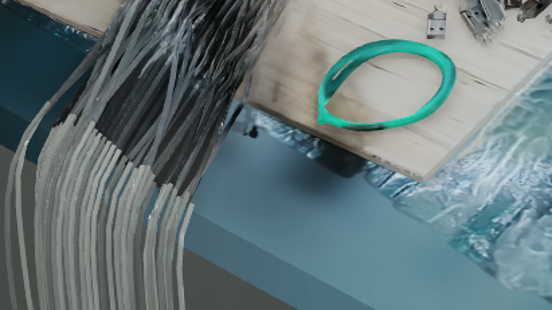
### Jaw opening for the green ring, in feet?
About 0.3 ft

